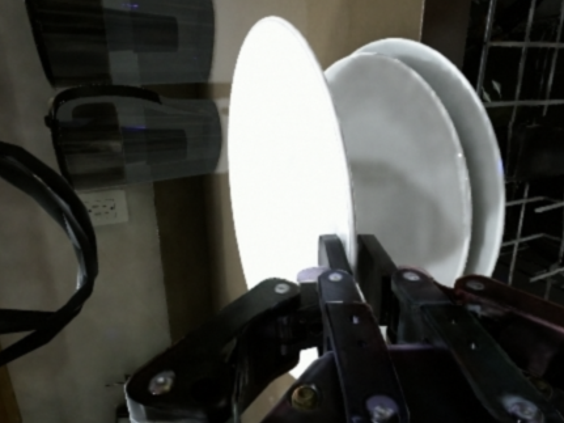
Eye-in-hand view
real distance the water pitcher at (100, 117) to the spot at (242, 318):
57.4cm.
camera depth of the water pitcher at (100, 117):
58.4cm.
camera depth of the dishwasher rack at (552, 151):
45.1cm.
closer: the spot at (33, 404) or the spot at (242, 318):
The spot at (242, 318).
